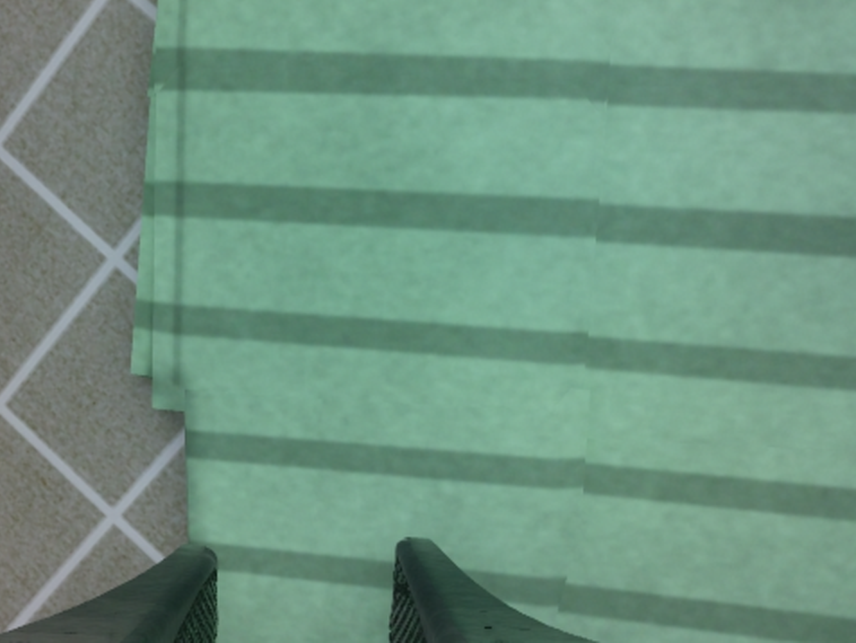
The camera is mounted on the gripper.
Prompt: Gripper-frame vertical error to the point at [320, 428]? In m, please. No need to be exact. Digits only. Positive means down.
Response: -0.02

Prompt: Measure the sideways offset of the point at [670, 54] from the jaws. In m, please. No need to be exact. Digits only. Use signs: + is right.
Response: 0.07

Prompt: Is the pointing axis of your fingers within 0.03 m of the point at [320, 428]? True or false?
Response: true

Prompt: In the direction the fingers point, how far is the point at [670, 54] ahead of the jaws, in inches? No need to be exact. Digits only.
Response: 1

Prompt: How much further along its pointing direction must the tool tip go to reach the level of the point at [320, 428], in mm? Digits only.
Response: 39

